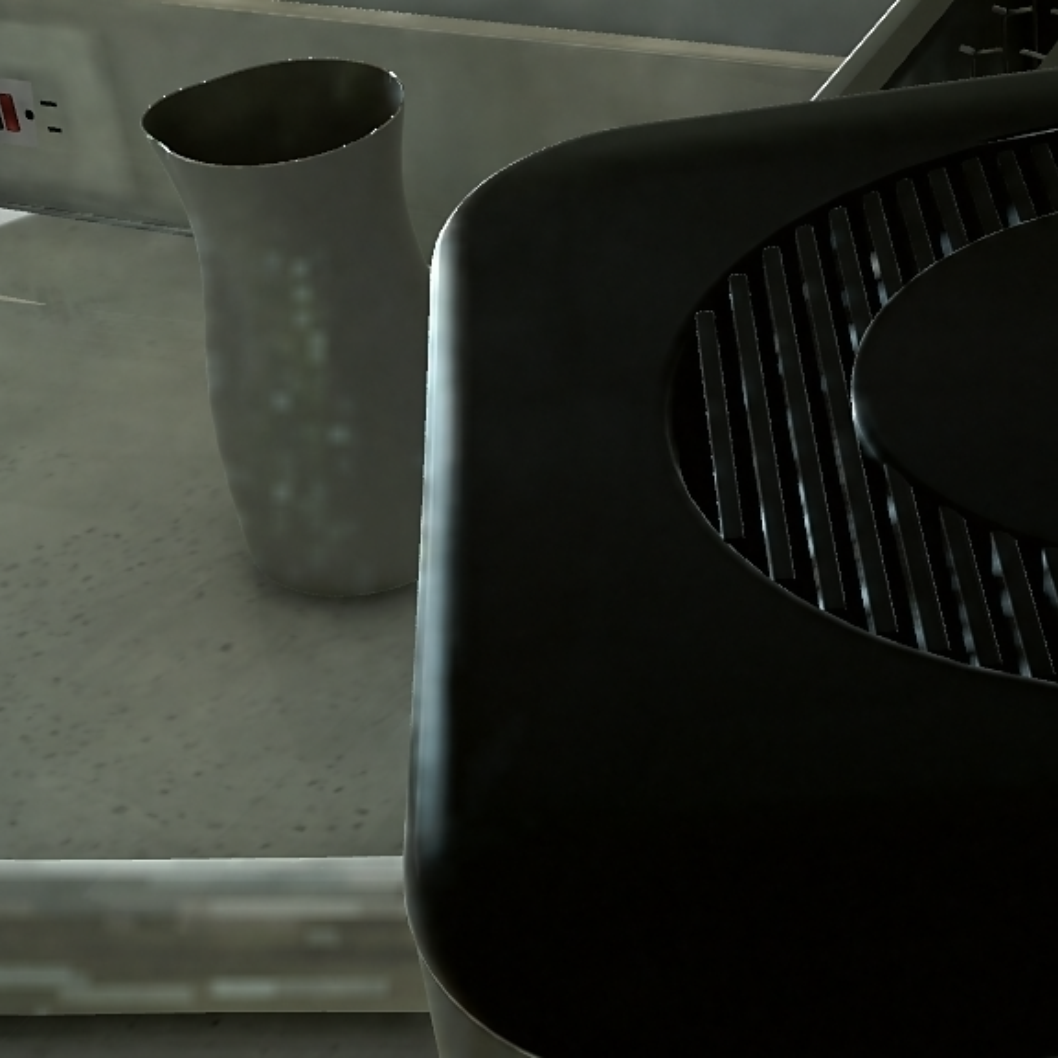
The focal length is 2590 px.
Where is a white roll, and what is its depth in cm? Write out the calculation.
Location: (173, 945)
Endpoints: (124, 860), (126, 1013)
Size in the image = √((126 - 124)² + (1013 - 860)²) = 153 px
Physical size ≈ 4.1 cm
Distance from the camera = focal length · physical size / size in the image = 2590 · 4.1 / 153 = 69.4 cm
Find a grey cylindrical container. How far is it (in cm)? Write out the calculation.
Location: (324, 265)
Endpoints: (262, 64), (388, 589)
Size in the image = √((388 - 262)² + (589 - 64)²) = 540 px
Physical size ≈ 17.6 cm
Distance from the camera = focal length · physical size / size in the image = 2590 · 17.6 / 540 = 84.4 cm
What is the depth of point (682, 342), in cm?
29.5
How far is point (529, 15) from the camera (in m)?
0.981
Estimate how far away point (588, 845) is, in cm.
22.6
